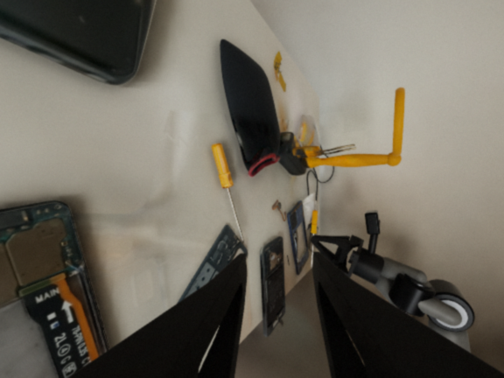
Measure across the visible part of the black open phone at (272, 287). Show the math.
Real span ~ 15.9 cm
Endpoints: (271, 241), (274, 328)
Apparent span = sqrt((274 - 271)**2 + (328 - 241)**2) = 87 px
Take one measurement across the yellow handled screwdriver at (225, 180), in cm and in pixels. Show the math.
Real span ~ 13.6 cm
Endpoints: (215, 143), (244, 243)
Apparent span = sqrt((244 - 215)**2 + (243 - 143)**2) = 104 px
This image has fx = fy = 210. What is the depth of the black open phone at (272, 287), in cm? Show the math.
Depth = focal length * real span / apparent span = 210 * 15.9 / 87 = 38.4 cm
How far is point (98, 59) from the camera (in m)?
0.132
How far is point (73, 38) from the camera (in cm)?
12.1
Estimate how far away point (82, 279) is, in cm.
13.8
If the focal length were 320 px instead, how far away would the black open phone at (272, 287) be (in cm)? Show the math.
Depth = focal length * real span / apparent span = 320 * 15.9 / 87 = 58.5 cm
